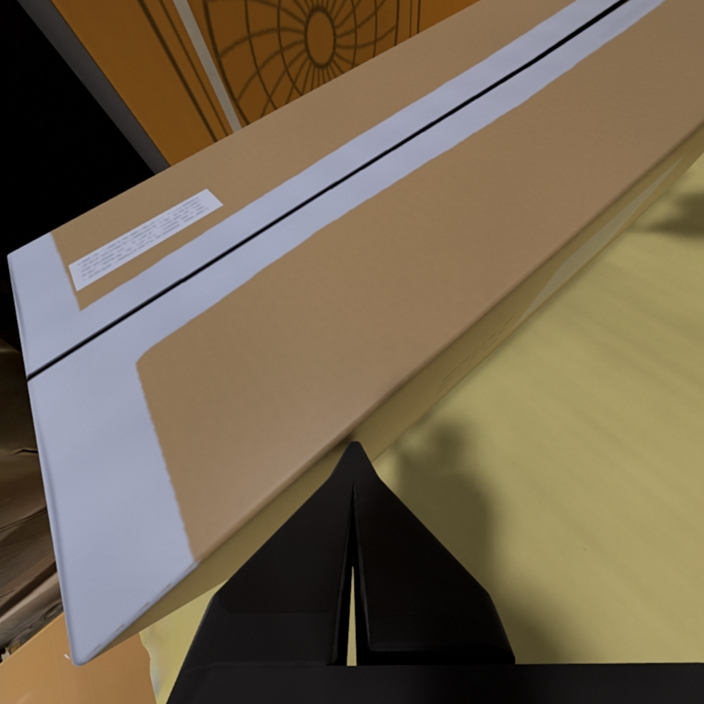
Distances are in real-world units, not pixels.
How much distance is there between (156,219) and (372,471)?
21.7cm

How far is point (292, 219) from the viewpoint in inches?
6.36

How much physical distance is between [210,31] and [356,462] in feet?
1.25

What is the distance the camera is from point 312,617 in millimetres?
34

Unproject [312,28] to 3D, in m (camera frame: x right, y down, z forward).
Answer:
(-0.040, -0.344, 0.288)

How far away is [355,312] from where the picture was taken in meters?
0.12

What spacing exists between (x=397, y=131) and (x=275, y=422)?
0.22m

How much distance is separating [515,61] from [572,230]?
195mm

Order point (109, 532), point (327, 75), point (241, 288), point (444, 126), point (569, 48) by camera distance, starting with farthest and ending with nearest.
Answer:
point (327, 75), point (569, 48), point (444, 126), point (241, 288), point (109, 532)

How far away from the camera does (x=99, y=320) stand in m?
0.15

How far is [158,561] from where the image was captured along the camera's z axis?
8.7cm

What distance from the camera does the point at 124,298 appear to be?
0.501ft

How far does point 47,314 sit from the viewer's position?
0.514ft

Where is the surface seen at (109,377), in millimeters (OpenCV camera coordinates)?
(-117, 13, 128)

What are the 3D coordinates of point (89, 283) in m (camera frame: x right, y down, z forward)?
(-0.159, -0.041, 0.164)

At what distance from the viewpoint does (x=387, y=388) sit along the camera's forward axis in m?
0.10

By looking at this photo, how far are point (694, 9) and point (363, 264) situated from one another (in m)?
0.36

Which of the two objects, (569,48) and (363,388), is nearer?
(363,388)

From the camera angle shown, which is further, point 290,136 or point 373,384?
point 290,136

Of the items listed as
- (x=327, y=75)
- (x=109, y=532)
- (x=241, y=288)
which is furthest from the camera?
(x=327, y=75)

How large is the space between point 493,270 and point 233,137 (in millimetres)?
239

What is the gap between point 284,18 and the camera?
0.27 m

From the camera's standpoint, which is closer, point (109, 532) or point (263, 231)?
point (109, 532)
